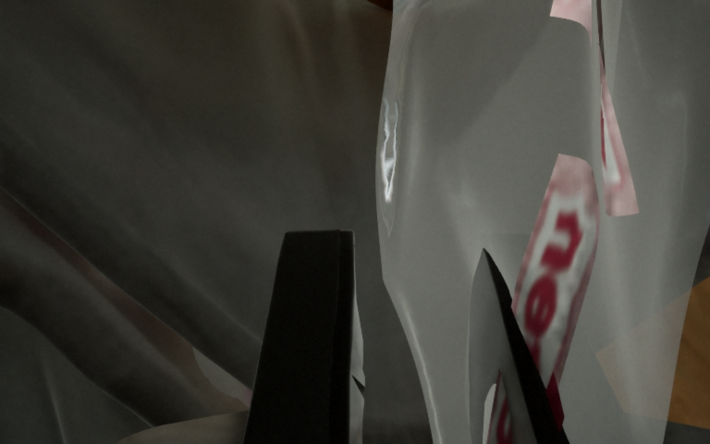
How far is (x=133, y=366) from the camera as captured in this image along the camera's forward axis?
0.274 metres

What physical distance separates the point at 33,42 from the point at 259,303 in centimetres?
12.0

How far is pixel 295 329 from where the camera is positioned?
69mm

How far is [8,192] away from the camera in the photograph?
252 millimetres

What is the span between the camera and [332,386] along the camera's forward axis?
63 millimetres

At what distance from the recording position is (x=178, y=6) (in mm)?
388

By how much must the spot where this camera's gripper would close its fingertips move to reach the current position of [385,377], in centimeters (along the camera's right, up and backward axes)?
(0.5, -4.9, -23.0)

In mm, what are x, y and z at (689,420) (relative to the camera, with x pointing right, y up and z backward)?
(477, -283, -1209)

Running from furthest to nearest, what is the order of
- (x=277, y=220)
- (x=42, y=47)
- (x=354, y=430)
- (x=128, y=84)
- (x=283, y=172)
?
(x=283, y=172), (x=277, y=220), (x=128, y=84), (x=42, y=47), (x=354, y=430)

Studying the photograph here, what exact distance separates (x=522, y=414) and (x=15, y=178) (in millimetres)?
218

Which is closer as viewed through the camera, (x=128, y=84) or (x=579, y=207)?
(x=579, y=207)

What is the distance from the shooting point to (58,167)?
255 millimetres

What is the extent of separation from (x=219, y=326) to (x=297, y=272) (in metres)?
0.207

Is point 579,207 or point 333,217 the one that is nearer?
point 579,207

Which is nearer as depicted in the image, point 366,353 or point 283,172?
point 366,353

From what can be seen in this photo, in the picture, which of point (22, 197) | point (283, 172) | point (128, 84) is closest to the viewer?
point (22, 197)

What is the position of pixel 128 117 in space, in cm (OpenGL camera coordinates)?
(-8.3, 3.8, -31.0)

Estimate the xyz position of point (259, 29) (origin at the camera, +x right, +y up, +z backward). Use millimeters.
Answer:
(-49, 99, -436)

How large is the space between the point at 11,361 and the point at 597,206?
41.0cm

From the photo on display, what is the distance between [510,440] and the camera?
0.216ft

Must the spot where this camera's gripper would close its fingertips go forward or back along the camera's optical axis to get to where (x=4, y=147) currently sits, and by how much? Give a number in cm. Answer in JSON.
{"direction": "forward", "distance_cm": 15.6}

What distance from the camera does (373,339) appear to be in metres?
0.333

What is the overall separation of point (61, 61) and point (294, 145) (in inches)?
4.94

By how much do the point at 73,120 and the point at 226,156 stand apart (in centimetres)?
8.3

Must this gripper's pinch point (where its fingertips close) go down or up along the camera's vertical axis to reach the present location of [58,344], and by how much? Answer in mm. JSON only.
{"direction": "down", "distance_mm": 29}

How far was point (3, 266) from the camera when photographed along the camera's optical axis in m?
0.263

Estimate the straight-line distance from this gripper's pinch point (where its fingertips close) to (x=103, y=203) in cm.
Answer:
19.3
